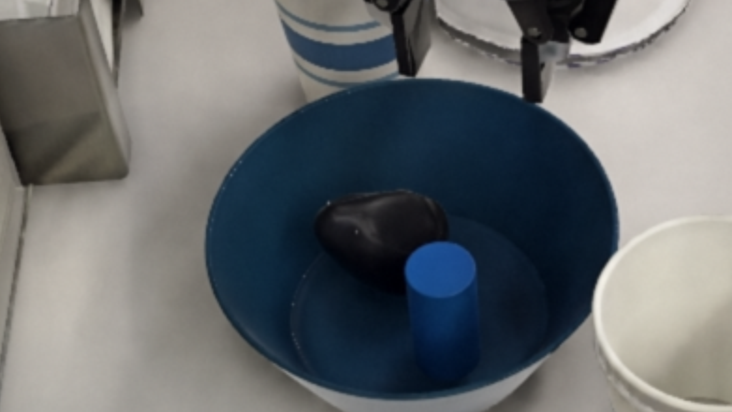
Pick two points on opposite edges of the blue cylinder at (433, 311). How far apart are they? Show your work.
True size ≈ 2.9 cm
Endpoints: (410, 314), (478, 307)
Apparent size = √((478 − 410)² + (314 − 307)²) = 68 px
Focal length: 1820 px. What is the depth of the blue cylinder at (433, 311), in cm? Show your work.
Distance = focal length × true size ÷ apparent size = 1820 × 2.9 ÷ 68 = 77.6 cm
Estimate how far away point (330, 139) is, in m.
0.83
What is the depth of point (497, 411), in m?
0.79
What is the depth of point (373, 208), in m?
0.79
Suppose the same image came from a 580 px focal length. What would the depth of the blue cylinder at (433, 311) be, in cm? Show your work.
Distance = focal length × true size ÷ apparent size = 580 × 2.9 ÷ 68 = 24.7 cm
